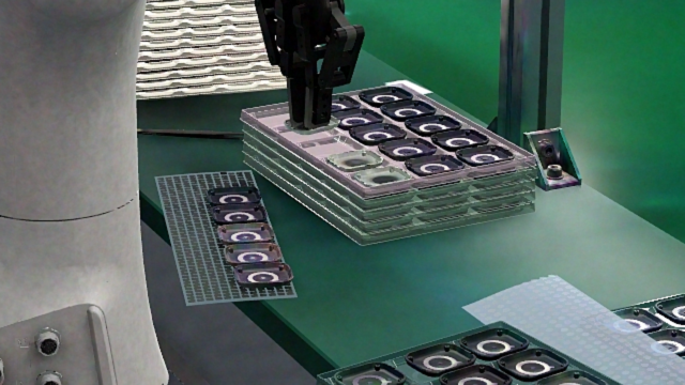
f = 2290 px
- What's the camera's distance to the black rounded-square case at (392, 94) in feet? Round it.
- 7 feet
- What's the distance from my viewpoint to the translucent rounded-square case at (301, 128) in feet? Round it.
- 6 feet
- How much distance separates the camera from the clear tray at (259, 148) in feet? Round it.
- 6 feet
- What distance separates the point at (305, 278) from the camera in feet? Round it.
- 6 feet
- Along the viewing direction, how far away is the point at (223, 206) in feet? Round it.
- 6 feet
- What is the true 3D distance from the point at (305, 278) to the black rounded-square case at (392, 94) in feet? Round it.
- 1 foot
